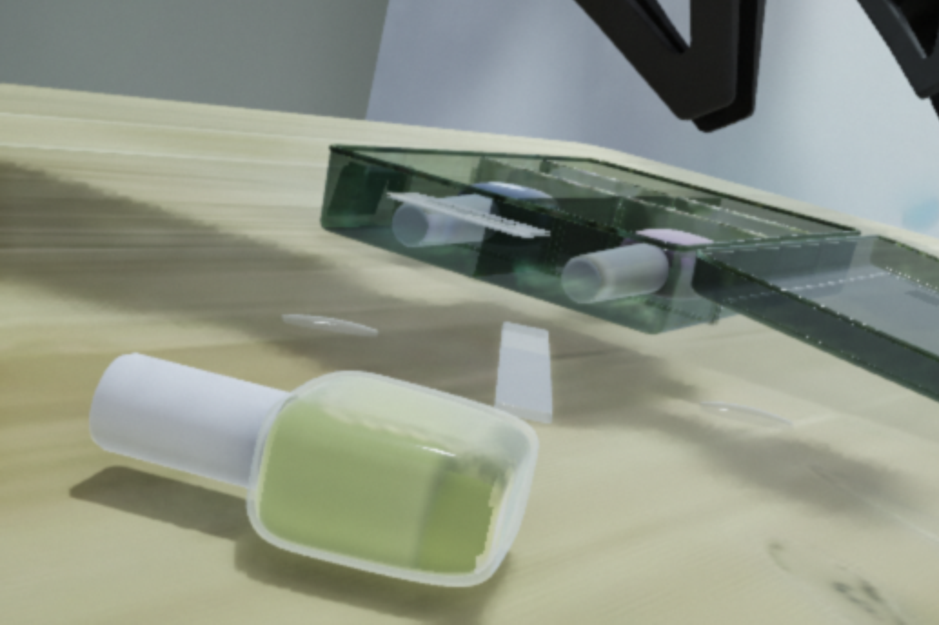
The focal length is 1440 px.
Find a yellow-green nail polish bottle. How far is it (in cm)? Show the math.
Position in the image: (340, 498)
Edges: (256, 443), (524, 510)
Apparent size = √((524 - 256)² + (510 - 443)²) = 276 px
Real size ≈ 4.2 cm
Depth = focal length · real size / apparent size = 1440 · 4.2 / 276 = 21.9 cm
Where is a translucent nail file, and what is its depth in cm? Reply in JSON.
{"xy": [520, 347], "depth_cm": 36.1}
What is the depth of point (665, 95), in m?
0.346
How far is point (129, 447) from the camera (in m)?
0.216
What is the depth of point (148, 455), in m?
0.216
